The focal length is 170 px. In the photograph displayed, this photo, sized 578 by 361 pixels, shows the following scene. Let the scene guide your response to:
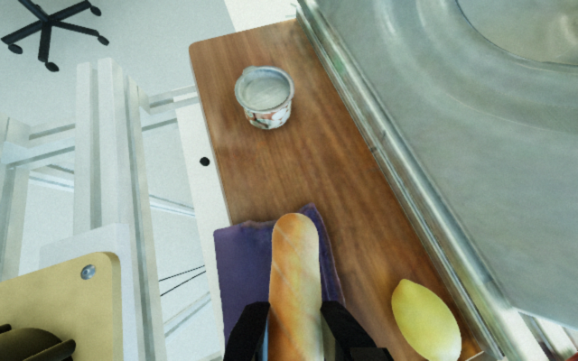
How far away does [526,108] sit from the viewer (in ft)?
0.325

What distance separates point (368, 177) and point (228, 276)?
6.87 inches

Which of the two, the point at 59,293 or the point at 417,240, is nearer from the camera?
the point at 59,293

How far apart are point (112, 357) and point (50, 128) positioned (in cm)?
31.2

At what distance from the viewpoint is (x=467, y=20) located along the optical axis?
5.05 inches

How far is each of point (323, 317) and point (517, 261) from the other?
0.130 metres

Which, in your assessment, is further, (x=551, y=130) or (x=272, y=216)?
(x=272, y=216)

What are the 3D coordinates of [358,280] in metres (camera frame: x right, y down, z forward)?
(0.066, 0.095, 0.165)

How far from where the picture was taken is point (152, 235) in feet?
0.567

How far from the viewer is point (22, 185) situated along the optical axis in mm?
243

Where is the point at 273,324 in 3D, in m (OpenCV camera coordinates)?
(-0.009, 0.079, 0.095)

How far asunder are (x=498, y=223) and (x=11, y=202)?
1.684 ft

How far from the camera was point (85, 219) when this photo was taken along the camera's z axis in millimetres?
144

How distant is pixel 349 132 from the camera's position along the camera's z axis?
0.216 meters

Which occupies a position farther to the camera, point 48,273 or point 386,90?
point 386,90

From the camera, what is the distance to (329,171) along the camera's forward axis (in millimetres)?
199

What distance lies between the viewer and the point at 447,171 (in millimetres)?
135
